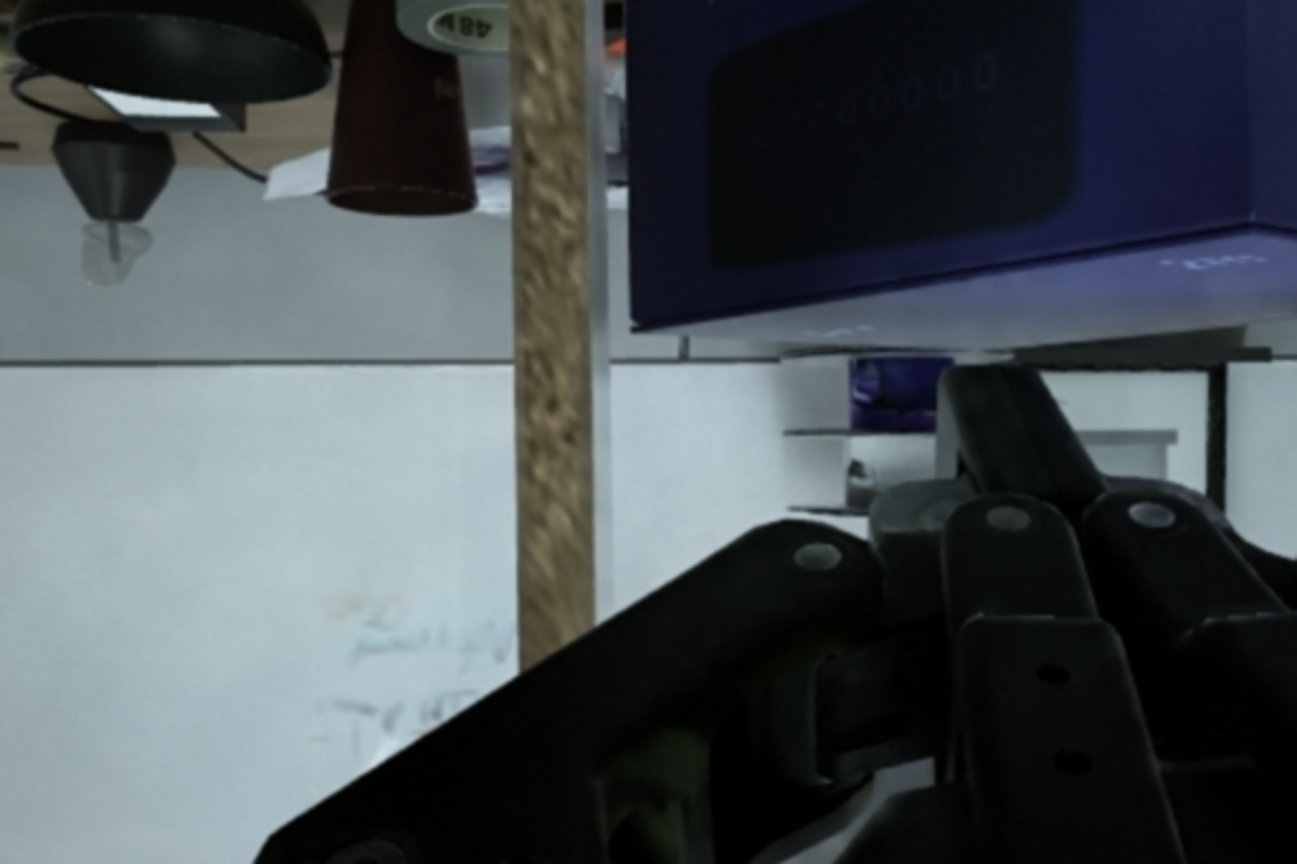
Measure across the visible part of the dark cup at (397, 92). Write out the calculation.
True span ≈ 7.1 cm
Endpoints: (339, 86), (463, 100)
Span in the image = √((463 - 339)² + (100 - 86)²) = 125 px
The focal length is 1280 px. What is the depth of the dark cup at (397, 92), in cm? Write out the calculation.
Depth = focal length × true span / span in the image = 1280 × 7.1 / 125 = 72.7 cm
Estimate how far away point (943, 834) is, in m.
0.09
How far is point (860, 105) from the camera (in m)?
0.26
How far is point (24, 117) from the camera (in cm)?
106.9
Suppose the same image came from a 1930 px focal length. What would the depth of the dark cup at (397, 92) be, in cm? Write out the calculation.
Depth = focal length × true span / span in the image = 1930 × 7.1 / 125 = 109.6 cm
